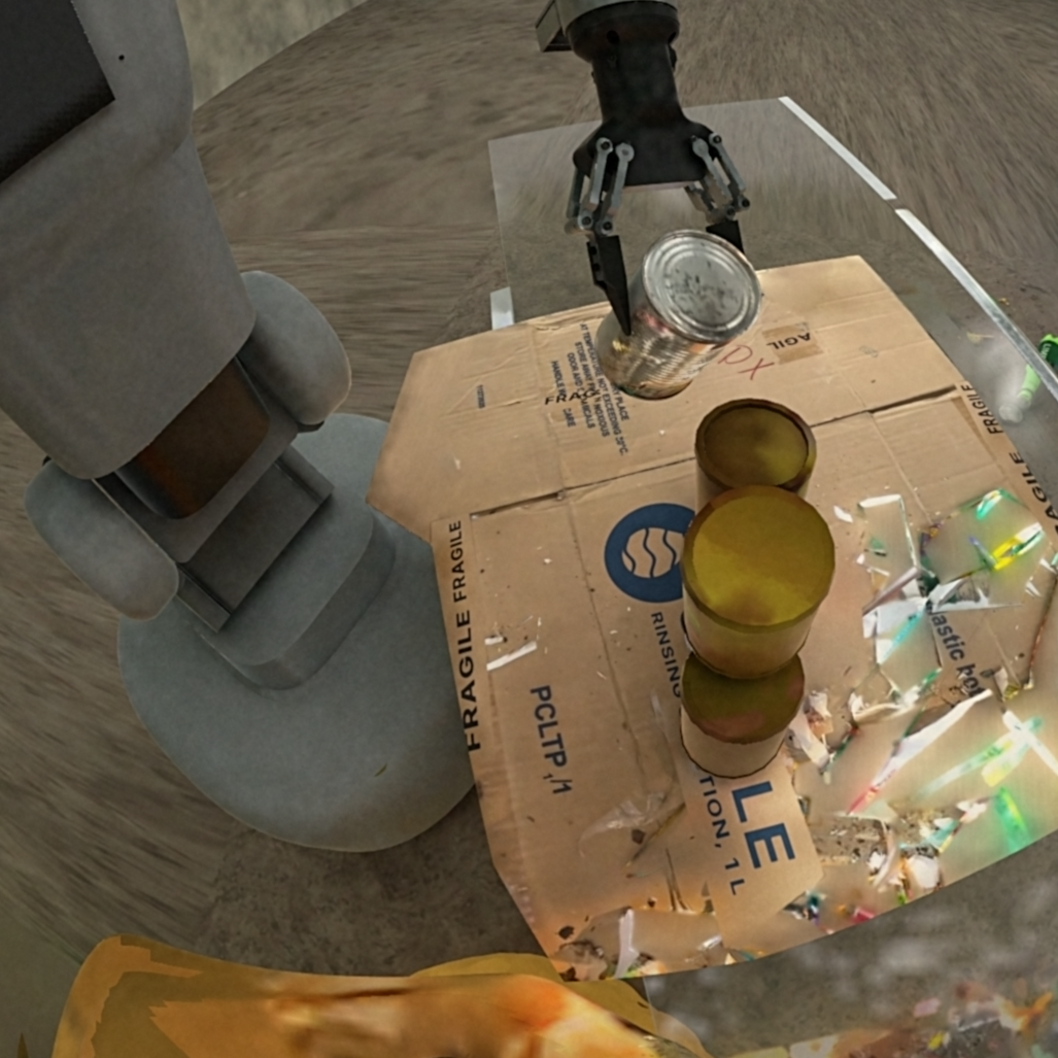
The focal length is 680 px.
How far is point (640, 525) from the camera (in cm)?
54.9
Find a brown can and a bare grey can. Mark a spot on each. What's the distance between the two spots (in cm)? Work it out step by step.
Brown can: pixel (761, 536), depth ~ 30.0 cm
Bare grey can: pixel (685, 329), depth ~ 37.4 cm
Offset in the image plane ~ 10.7 cm
Depth offset = 37.4 - 30.0 = 7.4 cm
Total distance = sqrt(offset in the image plane**2 + depth offset**2) = sqrt(10.7**2 + 7.4**2) = 13.0 cm
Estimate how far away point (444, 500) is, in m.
0.58
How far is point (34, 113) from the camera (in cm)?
19.8
